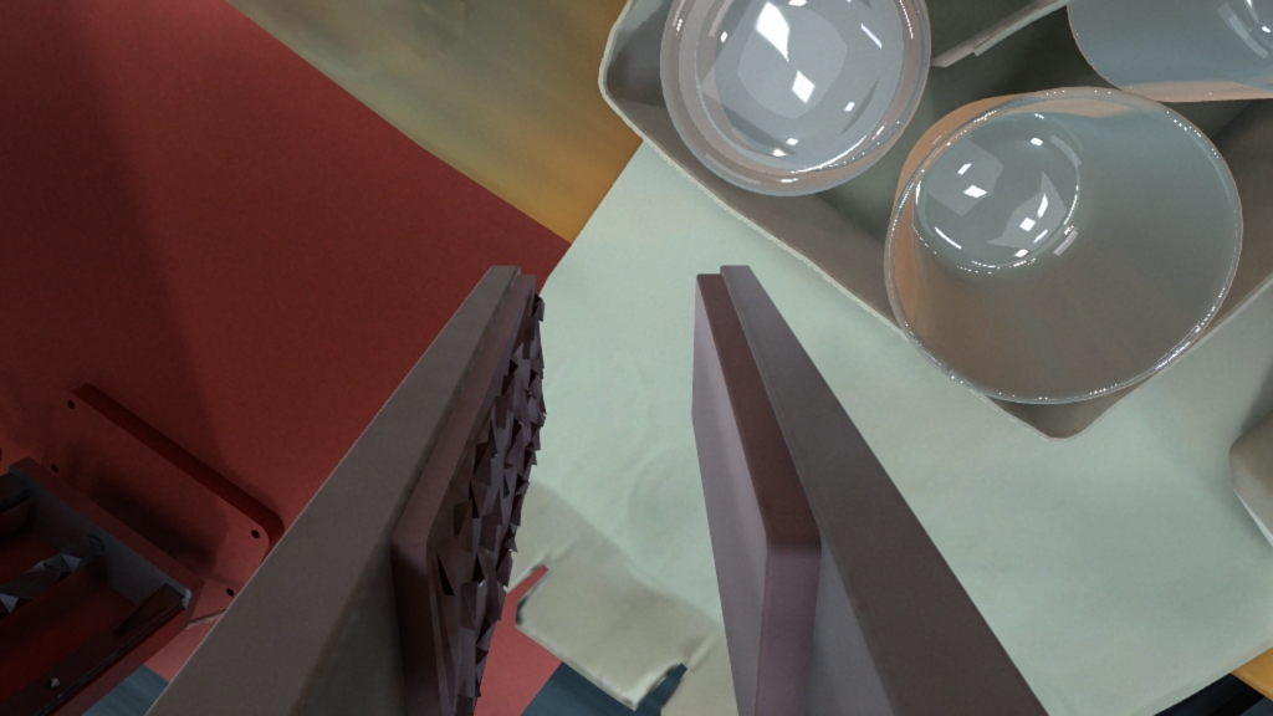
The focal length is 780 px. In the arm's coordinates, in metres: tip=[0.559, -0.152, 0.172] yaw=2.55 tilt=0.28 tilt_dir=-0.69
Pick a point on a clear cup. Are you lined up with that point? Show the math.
Clear cup: pixel (1013, 231)
Where the gripper would land: (746, 203)
Error right in the picture ≈ 0.060 m
Error up in the picture ≈ -0.002 m
Picture right, in the arm's axes = (cos(yaw), sin(yaw)) = (cos(2.55), sin(2.55)) = (-0.830, 0.558)
Picture up, in the arm's axes = (-sin(yaw), cos(yaw)) = (-0.558, -0.830)
Move = error right * picture right + error up * picture up = 0.060 * (-0.830, 0.558) + (-0.002) * (-0.558, -0.830) = (-0.049, 0.035) m
Goal = tip + move = (0.559, -0.152) + (-0.049, 0.035) = (0.510, -0.117) m
Length of the move = sqrt((-0.049)^2 + 0.035^2) = 0.060 m
Lined up (within 0.02 m)? 0.060 >= 0.02, so no
